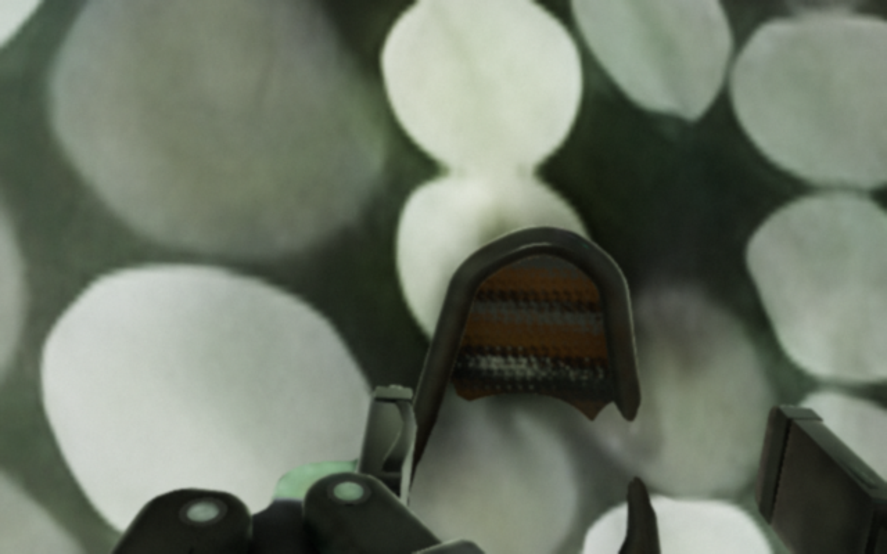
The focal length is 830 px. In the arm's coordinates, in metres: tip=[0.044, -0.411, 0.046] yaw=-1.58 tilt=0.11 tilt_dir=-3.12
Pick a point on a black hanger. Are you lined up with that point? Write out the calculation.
Black hanger: pixel (578, 313)
Spot straight below the gripper: (554, 343)
Gap right in the image ≈ 0.005 m
Gap up in the image ≈ 0.008 m
Image right, in the arm's axes = (cos(yaw), sin(yaw)) = (cos(-1.58), sin(-1.58)) = (-0.009, -1.000)
Image up, in the arm's axes = (-sin(yaw), cos(yaw)) = (1.000, -0.009)
Move = gap right × image right + gap up × image up = 0.005 × (-0.009, -1.000) + 0.008 × (1.000, -0.009) = (0.008, -0.005) m
New position = tip + move = (0.044, -0.411) + (0.008, -0.005) = (0.052, -0.416) m
Length of the move = √(0.008² + (-0.005)²) = 0.009 m
Lined up (within 0.02 m)? 0.009 < 0.02, so yes
